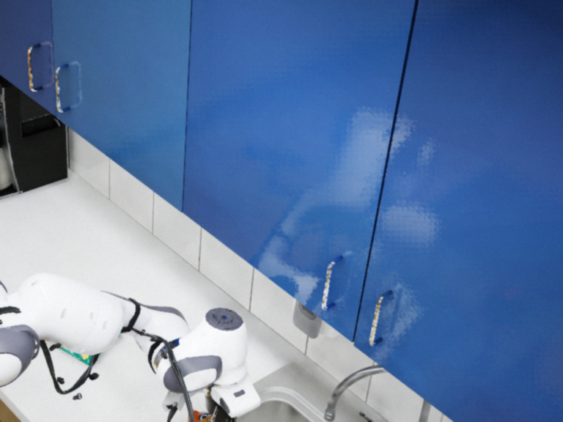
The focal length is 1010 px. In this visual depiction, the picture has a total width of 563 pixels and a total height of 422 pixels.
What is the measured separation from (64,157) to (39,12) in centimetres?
90.2

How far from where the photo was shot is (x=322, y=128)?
156.2 centimetres

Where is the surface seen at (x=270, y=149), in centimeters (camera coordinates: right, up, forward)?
(-1.8, 10.2, 167.5)

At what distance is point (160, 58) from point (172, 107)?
0.297ft

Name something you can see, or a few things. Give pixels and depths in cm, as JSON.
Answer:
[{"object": "faucet spout", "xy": [338, 391], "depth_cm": 201.3}]

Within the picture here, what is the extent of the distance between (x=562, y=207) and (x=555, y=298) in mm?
136

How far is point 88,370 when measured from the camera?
1729 millimetres

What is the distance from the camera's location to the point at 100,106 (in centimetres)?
203.1

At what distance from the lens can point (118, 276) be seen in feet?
8.694

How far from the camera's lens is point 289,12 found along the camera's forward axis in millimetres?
1523

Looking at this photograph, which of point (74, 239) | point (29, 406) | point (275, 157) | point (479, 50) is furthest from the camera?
point (74, 239)

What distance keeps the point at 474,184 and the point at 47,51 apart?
43.19 inches

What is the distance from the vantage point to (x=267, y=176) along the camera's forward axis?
1.709 m

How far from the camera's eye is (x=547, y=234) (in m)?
1.313

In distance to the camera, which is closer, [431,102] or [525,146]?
[525,146]

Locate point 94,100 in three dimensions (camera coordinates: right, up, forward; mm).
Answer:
(-379, 225, 2038)

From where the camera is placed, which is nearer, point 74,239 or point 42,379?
point 42,379

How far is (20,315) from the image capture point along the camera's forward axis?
61.76 inches
